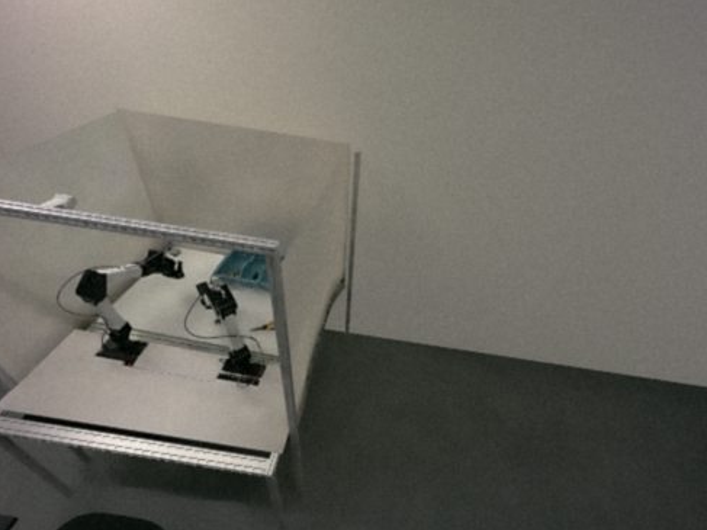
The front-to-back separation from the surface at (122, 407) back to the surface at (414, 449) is 0.62 meters.
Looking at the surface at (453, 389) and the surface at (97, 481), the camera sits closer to the surface at (97, 481).
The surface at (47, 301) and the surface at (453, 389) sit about 2.43 meters from each other.
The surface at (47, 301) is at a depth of 1.77 meters.
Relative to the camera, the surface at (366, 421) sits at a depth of 2.37 meters.
